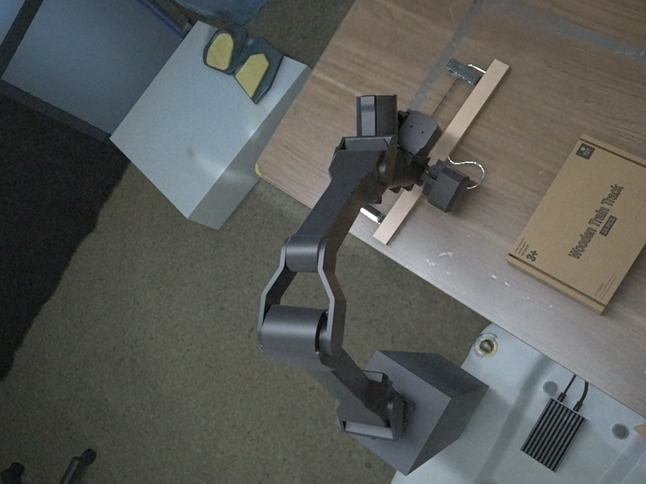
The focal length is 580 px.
Pick the farther one: the wooden trouser hanger at [481, 99] or the white box at [232, 112].
=> the white box
Need depth of the cardboard box at [583, 234] from the camera.
=> 79.9 centimetres
Give me the direct distance from the surface at [275, 300] to the cardboard box at [583, 234].
=> 45.5 centimetres
Depth of the surface at [598, 314] from the viewer?
=> 82.5 centimetres
Report the depth value at the surface at [622, 44].
=> 88.7 centimetres
